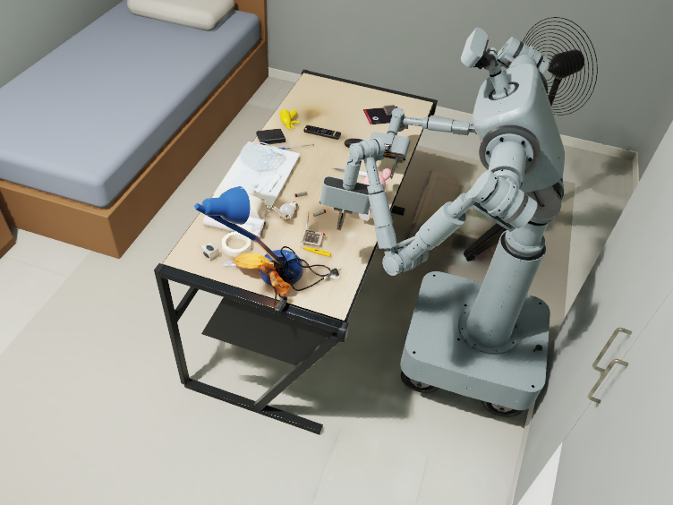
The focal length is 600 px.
Of the orange cloth at (249, 261) and the white rectangular slab at (284, 173), the more distant from the viewpoint is the white rectangular slab.
A string stretched from the surface at (326, 434) to the surface at (362, 443) would measure 16 cm.
The distance between the lens and the black cord at (332, 273) is 207 cm.
